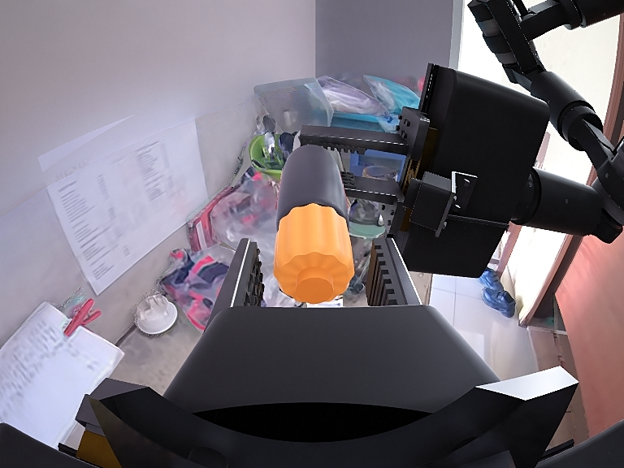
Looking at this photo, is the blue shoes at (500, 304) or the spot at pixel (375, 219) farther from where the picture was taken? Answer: the blue shoes at (500, 304)
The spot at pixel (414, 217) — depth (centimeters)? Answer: about 15.8 cm
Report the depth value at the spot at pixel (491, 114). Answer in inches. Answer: about 5.9 in
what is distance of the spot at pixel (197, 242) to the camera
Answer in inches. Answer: about 22.3 in
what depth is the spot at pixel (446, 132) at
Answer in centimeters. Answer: about 15.7 cm
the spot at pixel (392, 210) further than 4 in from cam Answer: yes
